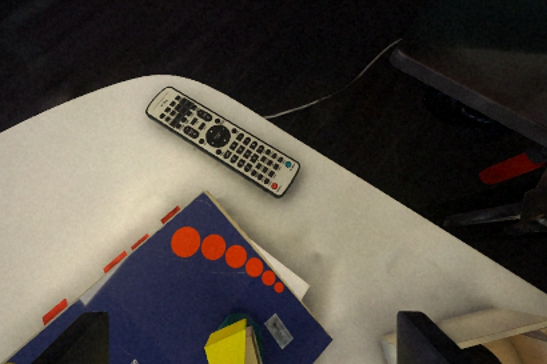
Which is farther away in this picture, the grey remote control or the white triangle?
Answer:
The grey remote control is farther.
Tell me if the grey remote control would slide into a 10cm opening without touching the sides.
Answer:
Yes
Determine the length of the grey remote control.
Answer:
I'd say 20.5cm.
